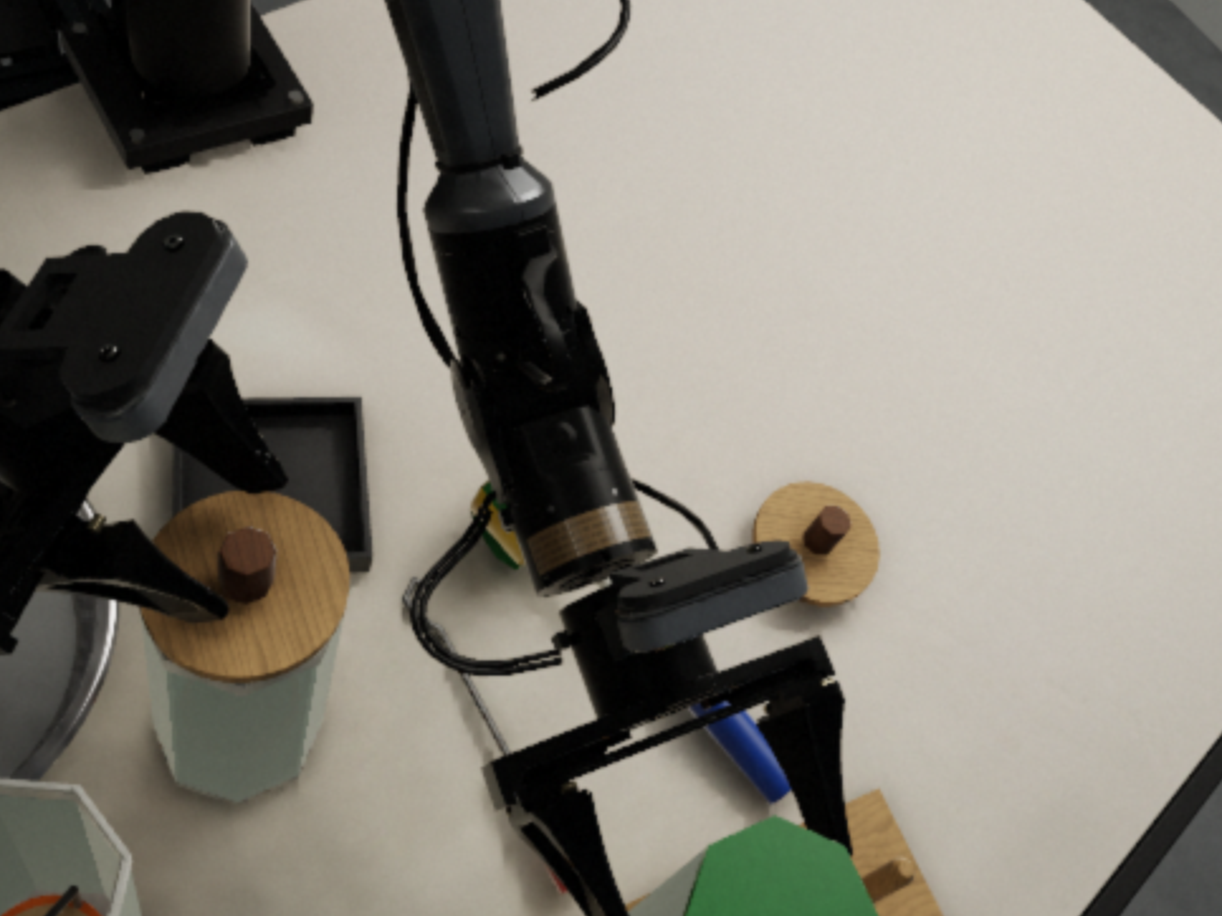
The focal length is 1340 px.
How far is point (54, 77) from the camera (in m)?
0.908
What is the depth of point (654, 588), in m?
0.517
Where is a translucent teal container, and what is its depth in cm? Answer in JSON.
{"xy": [193, 724], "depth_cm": 58.7}
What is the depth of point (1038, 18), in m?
1.223
